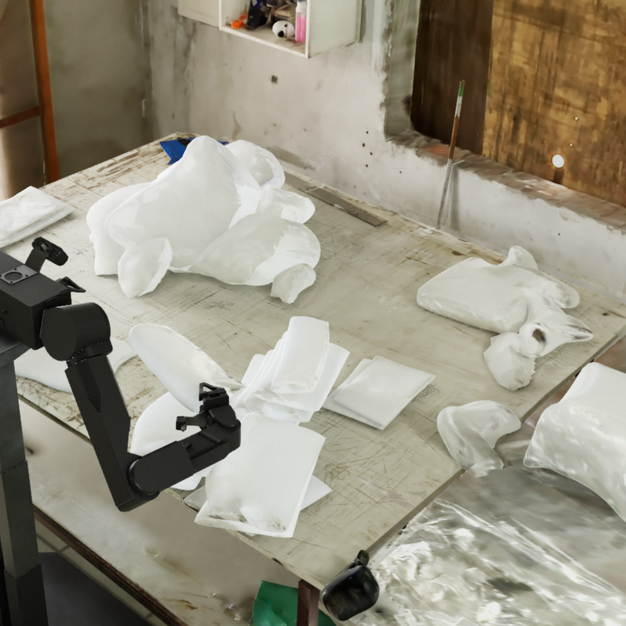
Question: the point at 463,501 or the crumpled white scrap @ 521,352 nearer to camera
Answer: point at 463,501

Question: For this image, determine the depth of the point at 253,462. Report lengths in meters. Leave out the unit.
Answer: 2.88

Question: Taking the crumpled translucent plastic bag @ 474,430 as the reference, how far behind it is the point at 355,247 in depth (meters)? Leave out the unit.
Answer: 1.00

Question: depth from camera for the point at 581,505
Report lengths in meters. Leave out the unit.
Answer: 3.00

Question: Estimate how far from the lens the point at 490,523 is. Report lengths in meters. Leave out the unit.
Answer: 2.93

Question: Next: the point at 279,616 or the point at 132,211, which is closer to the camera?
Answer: point at 279,616

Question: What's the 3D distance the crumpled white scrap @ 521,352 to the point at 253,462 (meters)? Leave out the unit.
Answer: 1.09

